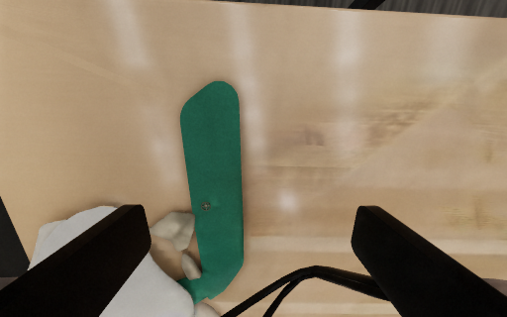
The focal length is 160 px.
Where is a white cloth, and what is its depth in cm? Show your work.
Pixel: (181, 225)
Endpoints: (162, 217), (192, 236)
Size in pixels = sqrt((192 - 162)**2 + (236 - 217)**2) = 36 px
True size ~ 4.5 cm
Depth = focal length * true size / size in pixels = 160 * 4.5 / 36 = 20.0 cm
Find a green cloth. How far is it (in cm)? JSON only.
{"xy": [213, 119], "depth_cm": 17.0}
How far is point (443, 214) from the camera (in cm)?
21.6
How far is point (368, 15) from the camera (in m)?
0.152
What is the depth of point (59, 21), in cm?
14.9
